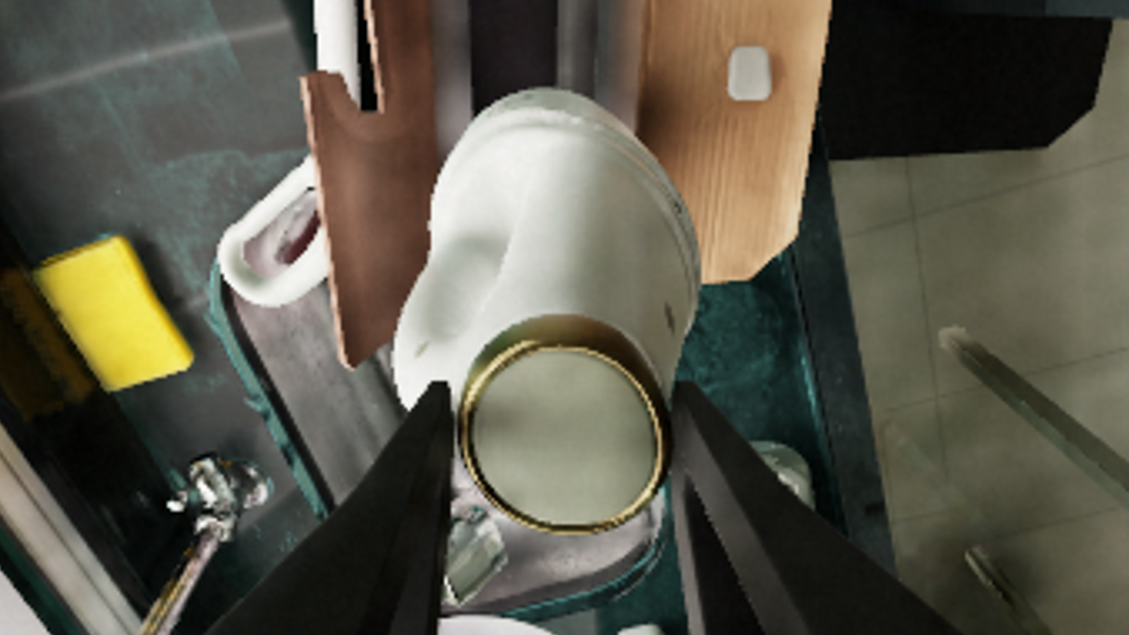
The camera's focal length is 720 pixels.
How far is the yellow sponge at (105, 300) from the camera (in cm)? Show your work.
Actual size ~ 11.0 cm
Endpoints: (77, 251), (149, 377)
Apparent size = sqrt((149 - 77)**2 + (377 - 251)**2) = 145 px
Depth = focal length * actual size / apparent size = 720 * 11.0 / 145 = 54.6 cm
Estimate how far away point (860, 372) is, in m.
0.566
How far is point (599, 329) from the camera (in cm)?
11.0
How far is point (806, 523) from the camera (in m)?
0.081
